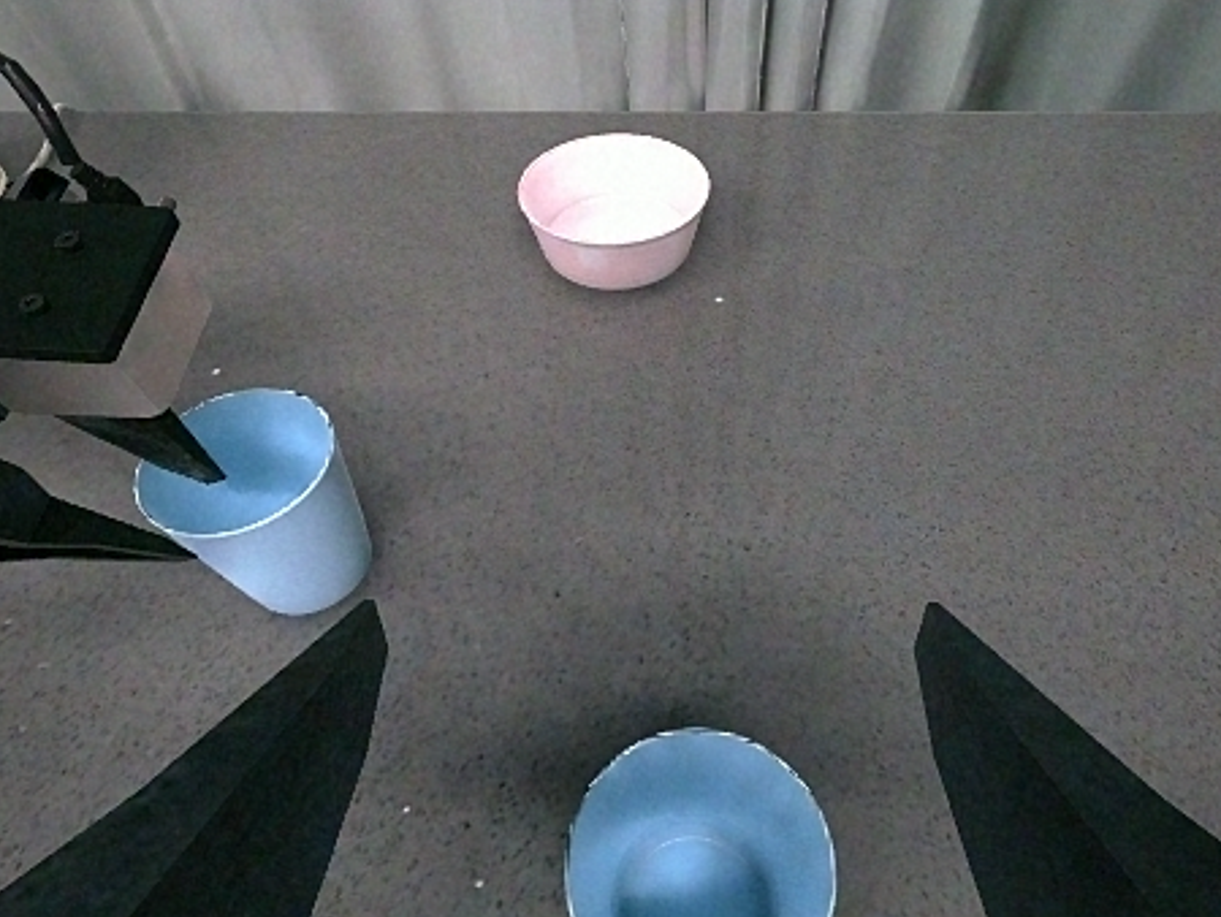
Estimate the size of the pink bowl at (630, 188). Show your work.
True size ~ 11.7 cm
Edges: (524, 211), (702, 211)
Apparent size = 702 - 524 = 178 px
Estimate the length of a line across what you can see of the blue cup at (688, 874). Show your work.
True size ~ 7.9 cm
Edges: (564, 874), (835, 874)
Apparent size = 835 - 564 = 271 px
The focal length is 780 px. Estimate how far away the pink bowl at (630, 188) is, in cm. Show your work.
Depth = focal length * true size / apparent size = 780 * 11.7 / 178 = 51.3 cm
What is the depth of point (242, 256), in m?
0.54
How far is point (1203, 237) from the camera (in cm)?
53.1
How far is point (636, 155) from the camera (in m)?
0.54
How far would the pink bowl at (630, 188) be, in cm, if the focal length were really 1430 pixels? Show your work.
Depth = focal length * true size / apparent size = 1430 * 11.7 / 178 = 94.0 cm
